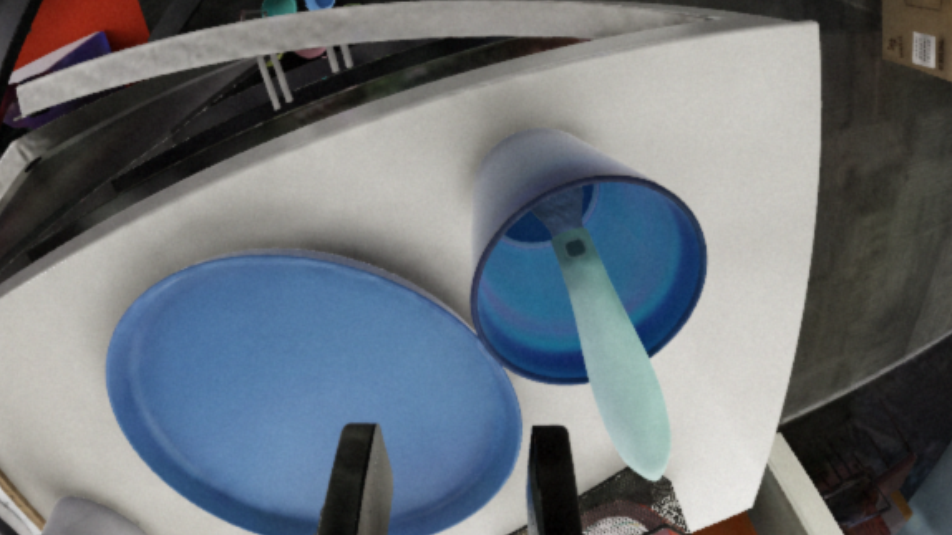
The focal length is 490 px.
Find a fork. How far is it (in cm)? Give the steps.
Position in the image: (602, 343)
Edges: (580, 345), (633, 328)
Size in pixels = sqrt((633 - 580)^2 + (345 - 328)^2) = 56 px
Actual size: about 1.9 cm
Distance = focal length * actual size / size in pixels = 490 * 1.9 / 56 = 16.6 cm
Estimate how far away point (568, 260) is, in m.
0.173
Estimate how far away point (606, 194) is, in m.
0.205
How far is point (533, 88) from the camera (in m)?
0.189
